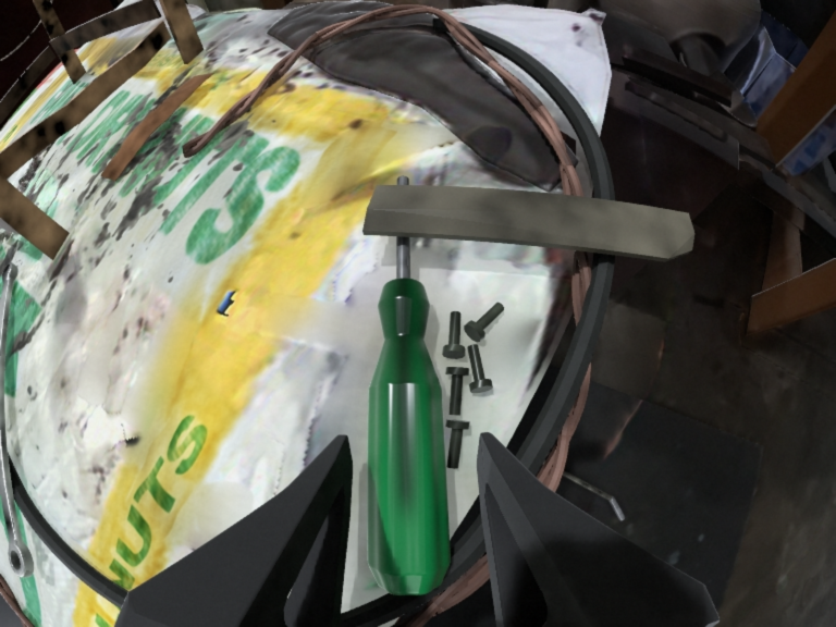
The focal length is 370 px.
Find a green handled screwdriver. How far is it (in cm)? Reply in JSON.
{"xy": [407, 533], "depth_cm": 9.1}
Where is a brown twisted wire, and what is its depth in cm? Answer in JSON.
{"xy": [567, 171], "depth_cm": 14.4}
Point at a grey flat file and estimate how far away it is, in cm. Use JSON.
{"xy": [621, 233], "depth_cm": 12.5}
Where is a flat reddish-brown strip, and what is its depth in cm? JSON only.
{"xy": [148, 121], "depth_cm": 16.9}
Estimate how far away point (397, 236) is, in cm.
13.5
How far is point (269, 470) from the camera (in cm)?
11.6
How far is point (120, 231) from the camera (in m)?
0.15
